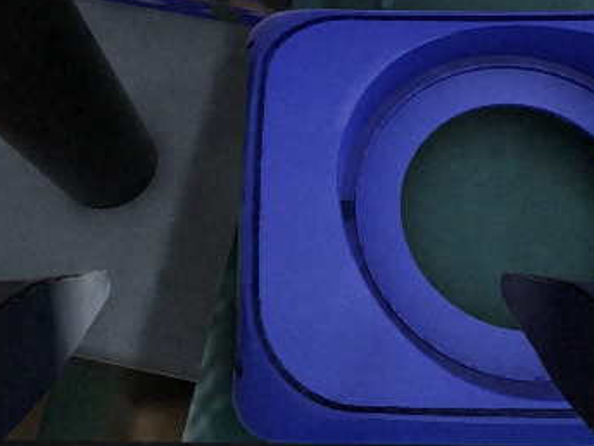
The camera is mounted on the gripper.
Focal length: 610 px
What's the depth to the spot at (470, 187), in centimeters? Roughly is fine. Leave out the unit.
26

Give me the depth of the spot at (135, 267). I need it in centimeters. Roughly is fine. Leave out the unit.
75

Is the spot at (114, 47) nearer to the camera than the spot at (382, 362), or the other way round?
spot at (382, 362)

depth of the spot at (337, 127)
I need it in centimeters. Roughly is fine. Leave out the unit.
21

Depth estimate for the spot at (294, 362), please. I need it in centimeters. Roughly is fine. Leave out the unit.
19

